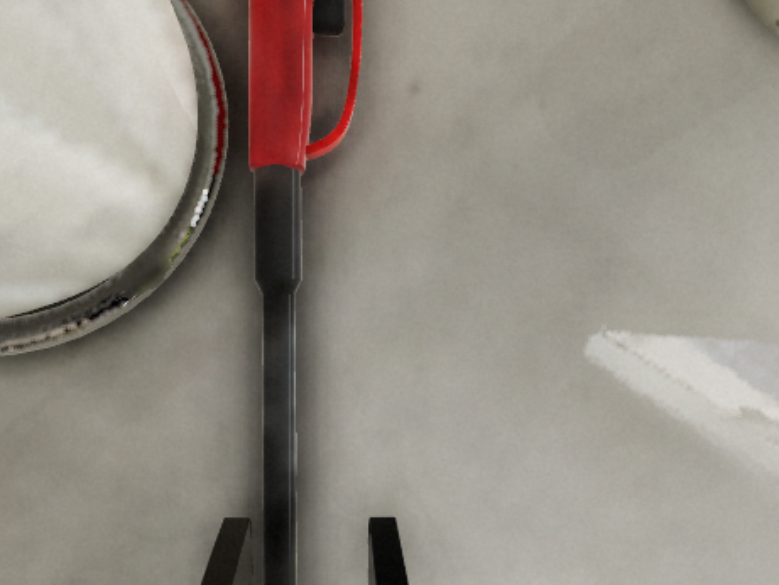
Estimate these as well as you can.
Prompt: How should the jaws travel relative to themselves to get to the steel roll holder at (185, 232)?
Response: 1.5 inches to the left; 3.3 inches up; 0.9 inches forward.

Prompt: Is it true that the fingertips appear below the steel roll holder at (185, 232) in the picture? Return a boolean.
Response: True.

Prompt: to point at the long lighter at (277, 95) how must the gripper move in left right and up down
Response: 0.4 inches to the left; 4.7 inches up.

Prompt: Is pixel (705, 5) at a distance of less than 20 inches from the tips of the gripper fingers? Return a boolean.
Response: True

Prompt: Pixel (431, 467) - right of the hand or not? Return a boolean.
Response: True

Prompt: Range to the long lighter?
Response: 5.1 inches.

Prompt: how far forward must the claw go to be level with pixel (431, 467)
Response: 1.0 inches.

